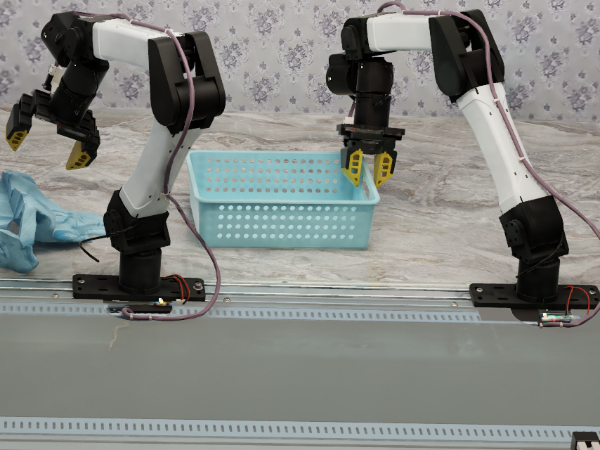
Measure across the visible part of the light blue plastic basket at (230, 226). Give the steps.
Real span: about 30.1 cm
Edges: (189, 198), (379, 200)
Apparent span = sqrt((379 - 189)^2 + (200 - 198)^2) = 190 px
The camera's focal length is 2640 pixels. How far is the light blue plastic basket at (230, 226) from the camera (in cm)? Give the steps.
Depth = focal length * real span / apparent span = 2640 * 30.1 / 190 = 418.2 cm
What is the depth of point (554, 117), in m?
4.81
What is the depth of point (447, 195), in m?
4.43
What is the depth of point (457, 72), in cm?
405.4
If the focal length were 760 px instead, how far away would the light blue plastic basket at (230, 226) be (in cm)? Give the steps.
Depth = focal length * real span / apparent span = 760 * 30.1 / 190 = 120.4 cm
